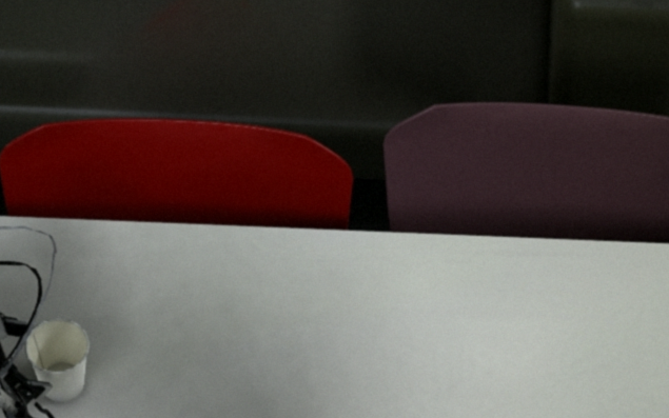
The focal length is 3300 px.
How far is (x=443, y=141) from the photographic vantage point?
168.34 inches

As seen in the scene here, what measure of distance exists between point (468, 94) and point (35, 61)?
63.4cm

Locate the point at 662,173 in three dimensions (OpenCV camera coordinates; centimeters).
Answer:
(42.6, -4.7, 428.7)

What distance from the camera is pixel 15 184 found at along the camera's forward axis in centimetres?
429.3

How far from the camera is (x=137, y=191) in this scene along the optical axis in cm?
432.5

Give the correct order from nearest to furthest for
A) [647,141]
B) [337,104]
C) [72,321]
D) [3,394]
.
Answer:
[3,394] < [72,321] < [647,141] < [337,104]

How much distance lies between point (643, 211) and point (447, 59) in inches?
22.74

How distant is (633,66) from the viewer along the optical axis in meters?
4.573

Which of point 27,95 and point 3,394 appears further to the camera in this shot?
point 27,95

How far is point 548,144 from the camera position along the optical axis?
4.279m

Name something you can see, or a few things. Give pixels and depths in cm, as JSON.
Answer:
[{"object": "white cup", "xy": [65, 346], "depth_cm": 403.6}]

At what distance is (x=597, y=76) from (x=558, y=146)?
34.1 cm

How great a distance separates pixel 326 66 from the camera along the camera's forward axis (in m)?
4.810

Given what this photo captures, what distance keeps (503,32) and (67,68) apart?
0.640m

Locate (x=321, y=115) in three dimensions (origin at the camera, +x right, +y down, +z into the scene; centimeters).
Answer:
(-1.8, -13.5, 476.4)

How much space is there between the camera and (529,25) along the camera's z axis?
4850 mm

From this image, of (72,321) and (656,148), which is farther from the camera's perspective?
(656,148)

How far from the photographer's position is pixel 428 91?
4.785 metres
